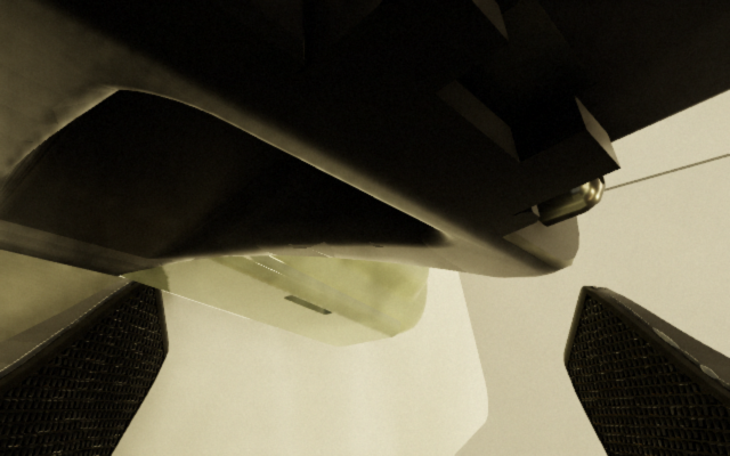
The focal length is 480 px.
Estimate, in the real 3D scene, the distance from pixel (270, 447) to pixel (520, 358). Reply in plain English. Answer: The distance is about 0.477 m.
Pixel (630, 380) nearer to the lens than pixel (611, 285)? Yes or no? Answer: Yes.
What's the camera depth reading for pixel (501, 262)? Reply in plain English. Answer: 0.039 m, roughly.
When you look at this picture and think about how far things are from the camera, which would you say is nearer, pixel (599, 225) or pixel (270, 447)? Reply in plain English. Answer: Closer: pixel (270, 447)
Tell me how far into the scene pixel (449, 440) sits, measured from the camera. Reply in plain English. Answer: About 0.310 m from the camera.
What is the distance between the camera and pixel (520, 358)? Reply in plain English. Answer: Roughly 0.583 m.
